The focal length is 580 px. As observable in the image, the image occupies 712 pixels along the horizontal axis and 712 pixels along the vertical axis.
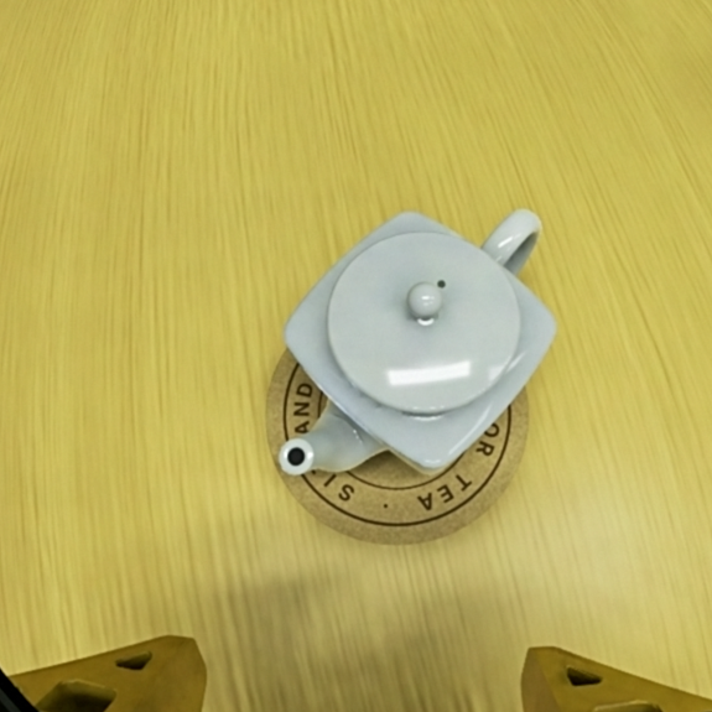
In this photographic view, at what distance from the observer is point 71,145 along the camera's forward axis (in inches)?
11.09

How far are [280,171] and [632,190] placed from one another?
0.545 ft

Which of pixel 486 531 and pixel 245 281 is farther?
pixel 245 281

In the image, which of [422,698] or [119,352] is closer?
[422,698]

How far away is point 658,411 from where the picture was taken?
0.210 meters

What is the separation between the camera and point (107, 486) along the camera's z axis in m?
0.220

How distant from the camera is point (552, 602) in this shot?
192 mm

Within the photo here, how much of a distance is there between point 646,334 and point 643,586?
4.04 inches

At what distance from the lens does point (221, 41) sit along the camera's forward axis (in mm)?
297

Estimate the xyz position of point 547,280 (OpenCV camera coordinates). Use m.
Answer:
(0.080, -0.031, 0.232)

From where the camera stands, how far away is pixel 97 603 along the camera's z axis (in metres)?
0.205

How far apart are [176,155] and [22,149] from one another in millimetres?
107

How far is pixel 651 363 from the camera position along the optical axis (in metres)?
0.217

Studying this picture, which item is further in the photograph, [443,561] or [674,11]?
[674,11]

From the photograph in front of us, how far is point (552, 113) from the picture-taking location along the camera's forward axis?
26.1 cm

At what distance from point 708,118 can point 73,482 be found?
0.359 metres

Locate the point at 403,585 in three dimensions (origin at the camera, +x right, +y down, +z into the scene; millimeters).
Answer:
(16, 83, 200)

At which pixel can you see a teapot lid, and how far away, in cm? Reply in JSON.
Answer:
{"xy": [440, 349], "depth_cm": 14.3}
